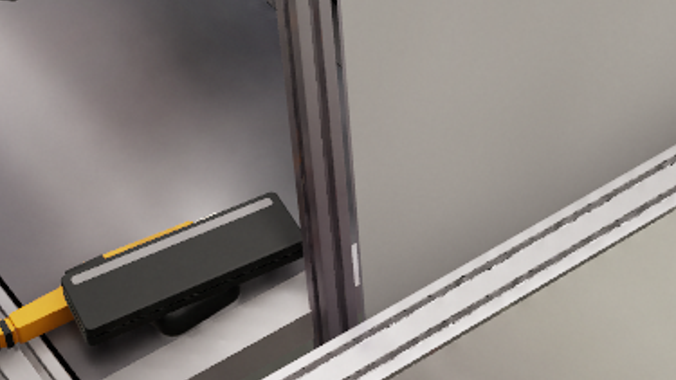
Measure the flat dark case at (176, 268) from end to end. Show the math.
Physical span ≈ 19.7 cm
Endpoints: (72, 313), (293, 219)
Span in pixels = sqrt((293 - 72)^2 + (313 - 219)^2) = 240 px
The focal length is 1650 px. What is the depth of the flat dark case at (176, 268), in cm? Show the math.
Depth = focal length * physical span / span in pixels = 1650 * 19.7 / 240 = 135.4 cm
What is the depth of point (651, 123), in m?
1.527
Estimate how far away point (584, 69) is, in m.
1.426
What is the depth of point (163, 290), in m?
1.337
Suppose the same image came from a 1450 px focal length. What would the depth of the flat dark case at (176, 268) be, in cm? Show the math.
Depth = focal length * physical span / span in pixels = 1450 * 19.7 / 240 = 119.0 cm
